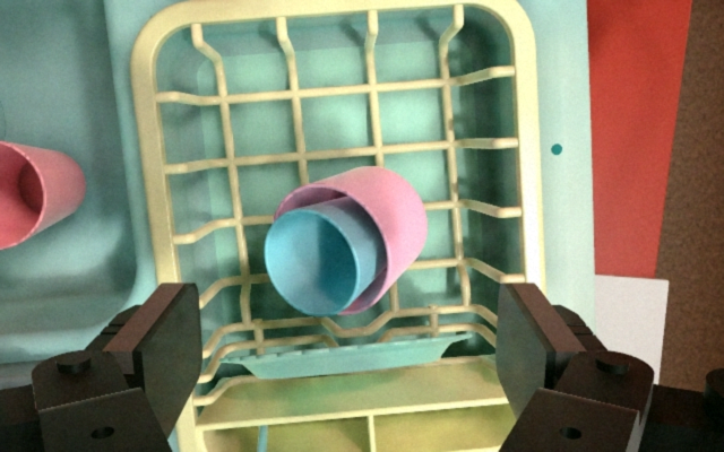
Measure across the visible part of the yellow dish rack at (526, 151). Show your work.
Real size ≈ 13.9 cm
Opposite edges: (146, 197), (539, 150)
Size in pixels = √((539 - 146)² + (197 - 150)²) = 396 px
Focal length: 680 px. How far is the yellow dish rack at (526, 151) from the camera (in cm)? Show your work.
Depth = focal length · real size / size in pixels = 680 · 13.9 / 396 = 23.9 cm
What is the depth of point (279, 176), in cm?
28.3
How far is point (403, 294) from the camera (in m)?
0.291
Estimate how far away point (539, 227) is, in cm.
24.3
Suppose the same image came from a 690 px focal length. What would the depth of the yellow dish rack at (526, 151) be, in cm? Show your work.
Depth = focal length · real size / size in pixels = 690 · 13.9 / 396 = 24.2 cm
